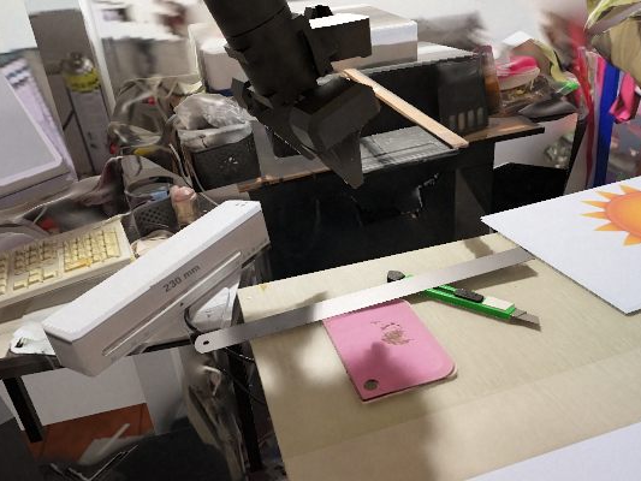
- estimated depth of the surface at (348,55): 18 in
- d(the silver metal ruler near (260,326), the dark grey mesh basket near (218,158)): 20 in
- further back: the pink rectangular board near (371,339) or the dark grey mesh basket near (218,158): The dark grey mesh basket
